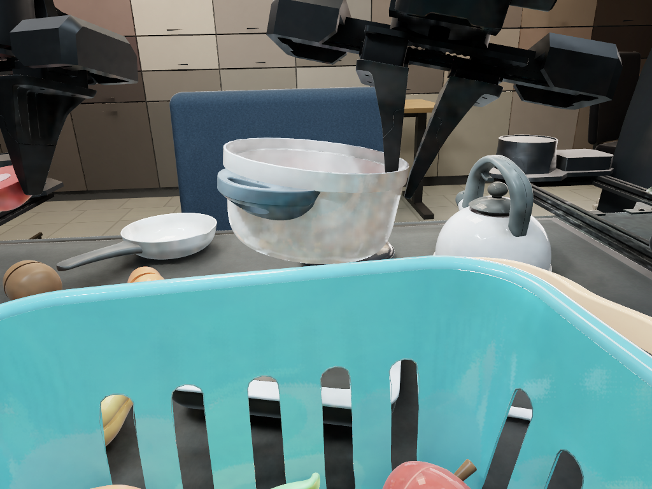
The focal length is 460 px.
What distance separates the white pot @ (x=266, y=189) from the camera in millimeters? -> Around 231 mm.
Find the depth of the white pan @ (x=188, y=235). (Unit: millimeters) -> Around 630 mm.
Could you figure out which of pixel (x=523, y=258) and pixel (x=500, y=137) is farther away? -> Pixel (x=500, y=137).
How far is the kettle lid @ (x=496, y=201) from me, looking through this camera in millimeters? -> Around 482 mm.
